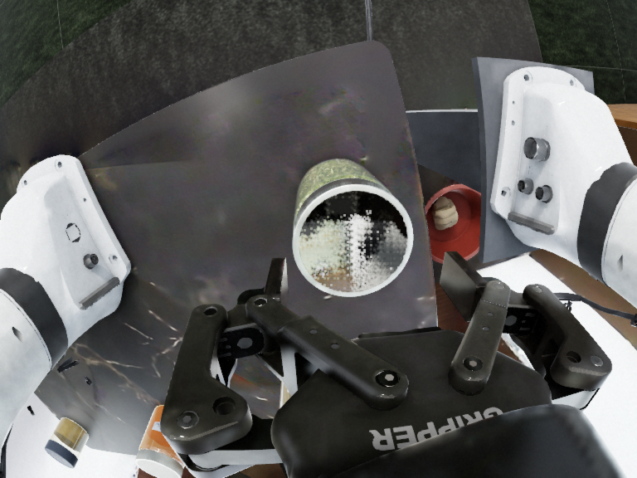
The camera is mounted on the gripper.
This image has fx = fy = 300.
> Could you tell me how far apart pixel <186, 257> and pixel <325, 144> really are?
Approximately 19.3cm.
> Give an estimate of the distance between pixel <300, 128> and pixel <114, 154>.
Just about 20.4cm.
> What's the range from the camera to pixel <285, 51>?
Approximately 82.0cm.
> Are the camera and pixel <186, 257> separated by more than 70cm? Reply YES or NO.
NO
> Please give distance of pixel <294, 126> from pixel <8, 231>.
Close to 32.6cm.
> I'd like the distance from the camera to pixel <114, 154>.
I'd say 26.5cm.
